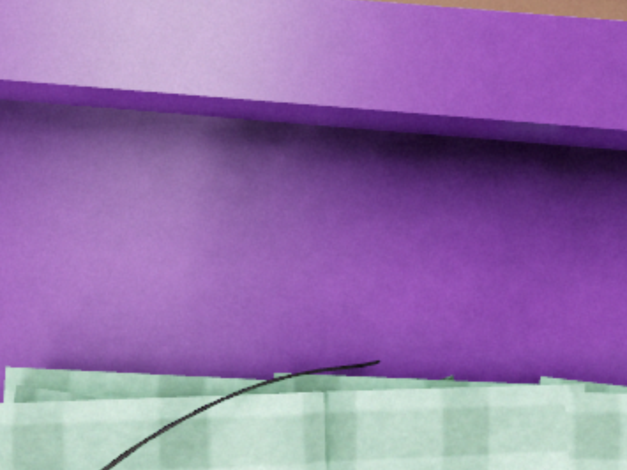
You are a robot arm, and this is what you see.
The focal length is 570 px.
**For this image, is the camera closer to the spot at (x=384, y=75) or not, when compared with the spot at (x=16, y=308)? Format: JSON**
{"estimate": true}

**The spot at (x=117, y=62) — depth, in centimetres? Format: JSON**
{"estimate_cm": 11.3}

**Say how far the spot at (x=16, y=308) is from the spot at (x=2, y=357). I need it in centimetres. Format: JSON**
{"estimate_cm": 1.7}

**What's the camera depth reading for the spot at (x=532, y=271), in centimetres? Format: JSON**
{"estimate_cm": 18.7}

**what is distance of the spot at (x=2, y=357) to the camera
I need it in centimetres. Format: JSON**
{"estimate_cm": 19.1}

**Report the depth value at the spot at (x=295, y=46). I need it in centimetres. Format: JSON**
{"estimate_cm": 11.3}

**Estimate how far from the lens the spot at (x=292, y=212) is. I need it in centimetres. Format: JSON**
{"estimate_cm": 18.5}

